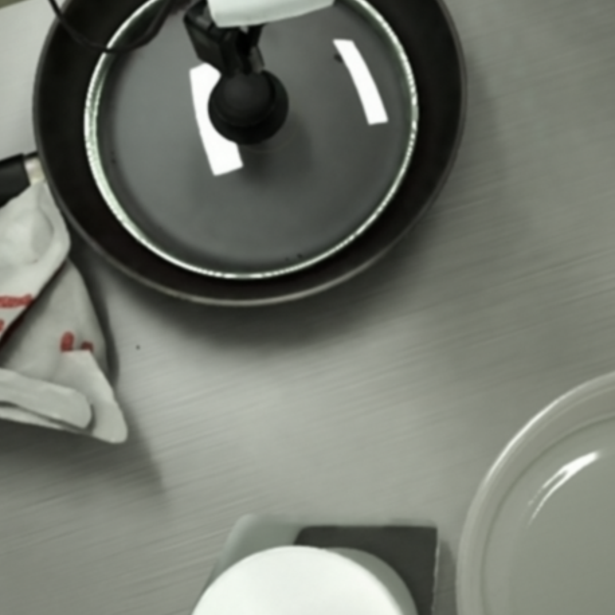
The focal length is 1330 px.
Estimate the camera's range to point (x=124, y=427).
[1] 35.2 inches
[2] 60.0 inches
[3] 102.3 inches
[4] 20.6 inches
1

What's the distance to point (x=392, y=539) from the camera position?
[1] 36.1 inches
[2] 130.7 inches
[3] 68.7 inches
1

How far is point (x=320, y=349) located from point (x=74, y=473)?
[1] 7.7 inches
[2] 13.4 inches
[3] 4.4 inches
1

